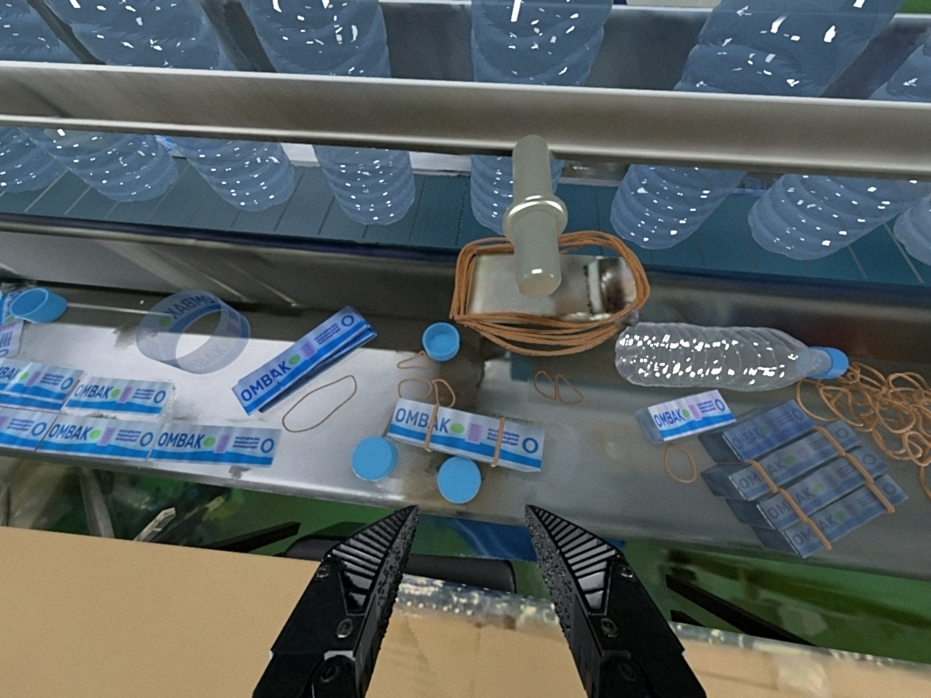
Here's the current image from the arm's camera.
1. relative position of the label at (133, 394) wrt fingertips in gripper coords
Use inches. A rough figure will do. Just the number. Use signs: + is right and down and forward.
(-12, -2, 4)
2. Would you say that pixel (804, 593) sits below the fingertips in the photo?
yes
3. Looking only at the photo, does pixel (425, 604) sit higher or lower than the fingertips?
lower
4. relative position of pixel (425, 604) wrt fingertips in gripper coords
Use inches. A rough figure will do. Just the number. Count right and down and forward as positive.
(-2, 7, 4)
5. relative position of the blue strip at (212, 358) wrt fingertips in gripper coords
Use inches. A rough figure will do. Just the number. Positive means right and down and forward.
(-9, -3, 4)
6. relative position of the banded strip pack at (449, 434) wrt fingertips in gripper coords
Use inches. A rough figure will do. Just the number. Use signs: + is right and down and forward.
(-1, -1, 2)
